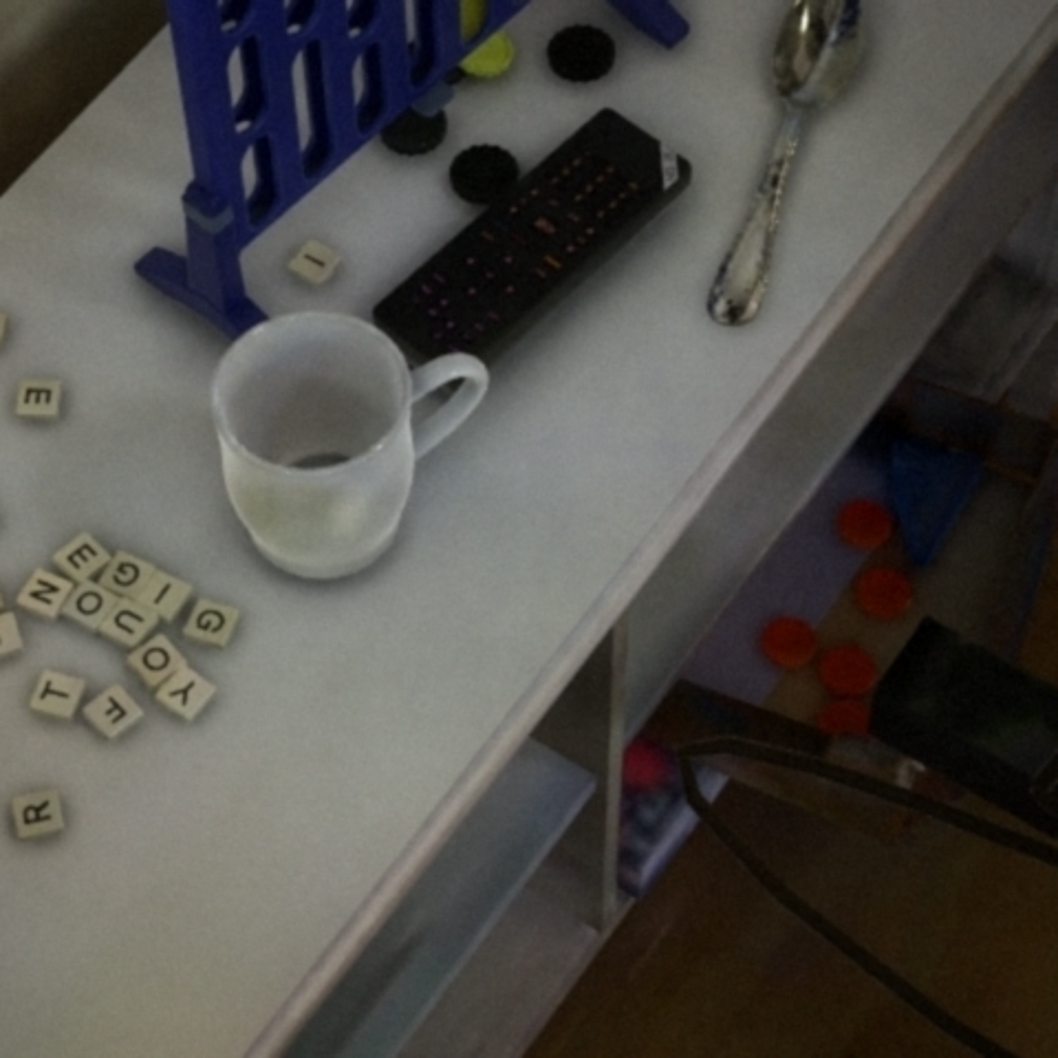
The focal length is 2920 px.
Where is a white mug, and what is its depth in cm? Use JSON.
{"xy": [344, 490], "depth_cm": 118.5}
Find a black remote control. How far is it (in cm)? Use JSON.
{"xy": [510, 270], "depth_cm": 130.8}
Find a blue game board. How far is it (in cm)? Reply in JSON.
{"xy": [206, 267], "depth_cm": 129.1}
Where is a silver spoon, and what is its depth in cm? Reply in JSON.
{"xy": [801, 65], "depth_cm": 139.2}
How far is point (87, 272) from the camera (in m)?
1.354
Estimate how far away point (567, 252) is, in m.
1.311
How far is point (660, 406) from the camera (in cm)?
129.6
